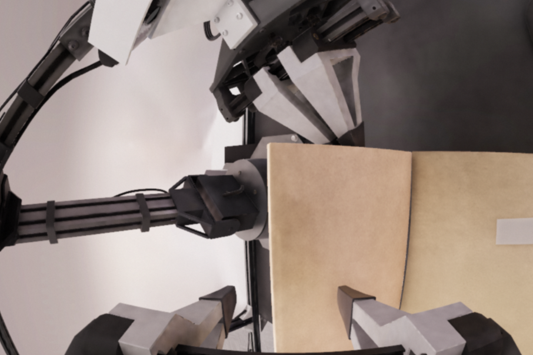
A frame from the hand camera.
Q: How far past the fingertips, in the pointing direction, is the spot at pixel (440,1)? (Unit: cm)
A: That'd be 14.3 cm.
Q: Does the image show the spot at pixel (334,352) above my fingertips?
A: No.
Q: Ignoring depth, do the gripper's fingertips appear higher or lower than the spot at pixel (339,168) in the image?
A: In the image, the gripper's fingertips appear lower than the spot at pixel (339,168).
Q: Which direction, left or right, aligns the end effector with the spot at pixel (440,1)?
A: It's right for the spot at pixel (440,1).
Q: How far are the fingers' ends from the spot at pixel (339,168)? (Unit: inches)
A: Estimated at 3.0 in.
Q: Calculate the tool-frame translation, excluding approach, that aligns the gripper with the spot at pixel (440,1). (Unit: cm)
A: The gripper should go 20.1 cm to the right and 29.4 cm up.
